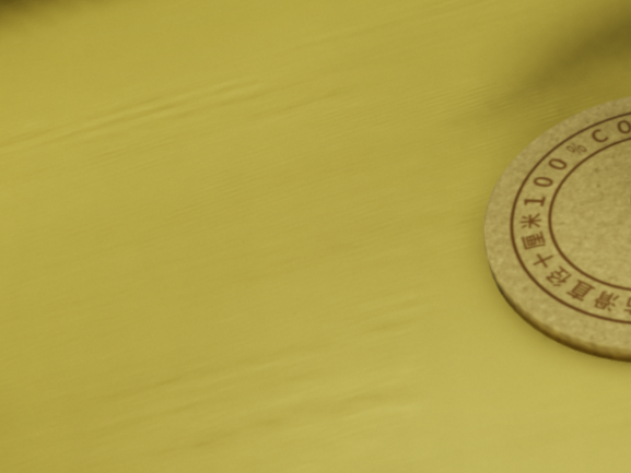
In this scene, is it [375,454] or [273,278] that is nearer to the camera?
[375,454]

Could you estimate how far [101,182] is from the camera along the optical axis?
1.408ft

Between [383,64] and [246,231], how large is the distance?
85mm

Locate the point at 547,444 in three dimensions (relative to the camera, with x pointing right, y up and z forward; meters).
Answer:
(0.058, -0.052, 0.301)

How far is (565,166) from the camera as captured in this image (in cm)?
35.6

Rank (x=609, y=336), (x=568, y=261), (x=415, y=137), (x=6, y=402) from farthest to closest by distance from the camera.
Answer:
(x=415, y=137)
(x=6, y=402)
(x=568, y=261)
(x=609, y=336)

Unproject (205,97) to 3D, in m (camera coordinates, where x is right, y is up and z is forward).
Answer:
(-0.041, 0.052, 0.446)

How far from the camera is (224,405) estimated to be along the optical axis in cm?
34.1

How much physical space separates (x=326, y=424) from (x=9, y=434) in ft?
0.329

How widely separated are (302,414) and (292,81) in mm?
150

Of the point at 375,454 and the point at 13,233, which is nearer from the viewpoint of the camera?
the point at 375,454

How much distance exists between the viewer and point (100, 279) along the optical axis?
0.394 metres

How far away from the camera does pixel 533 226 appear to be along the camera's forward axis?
343mm

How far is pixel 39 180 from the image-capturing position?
441 millimetres

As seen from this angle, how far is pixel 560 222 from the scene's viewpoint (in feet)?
1.120

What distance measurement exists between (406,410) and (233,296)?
0.075 metres

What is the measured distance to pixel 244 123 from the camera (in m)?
0.428

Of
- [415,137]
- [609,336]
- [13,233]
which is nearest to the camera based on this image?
[609,336]

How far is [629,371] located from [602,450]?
24 mm

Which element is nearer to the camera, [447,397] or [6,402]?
[447,397]

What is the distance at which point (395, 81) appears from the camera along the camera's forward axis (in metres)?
0.419

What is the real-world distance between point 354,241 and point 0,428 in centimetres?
12.1

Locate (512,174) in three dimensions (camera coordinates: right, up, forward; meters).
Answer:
(0.059, 0.019, 0.360)
